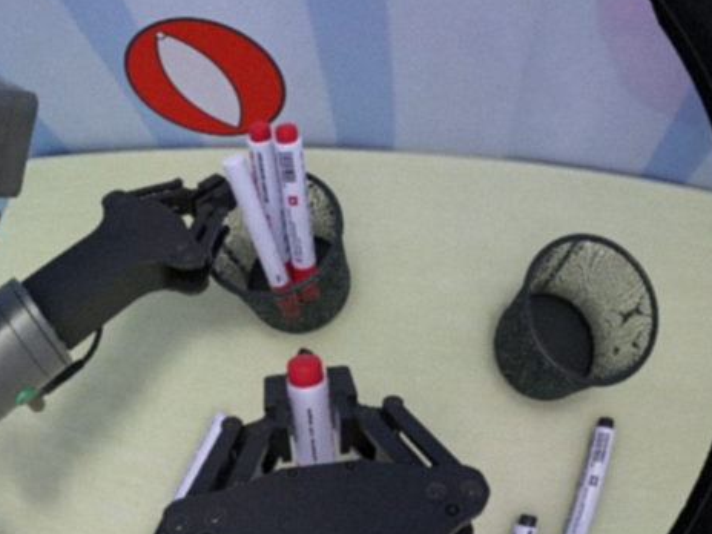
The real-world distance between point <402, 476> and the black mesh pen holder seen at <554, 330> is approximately 260 millimetres.
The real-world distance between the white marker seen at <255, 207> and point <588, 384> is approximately 221 millimetres.
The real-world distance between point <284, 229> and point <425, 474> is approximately 219 millimetres.
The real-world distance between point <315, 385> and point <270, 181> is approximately 154 millimetres.
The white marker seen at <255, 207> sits 274 millimetres from the camera.
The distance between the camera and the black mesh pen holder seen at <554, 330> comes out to 333 millimetres.
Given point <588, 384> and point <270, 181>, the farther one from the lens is point <270, 181>.
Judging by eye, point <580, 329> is 332 millimetres from the camera.
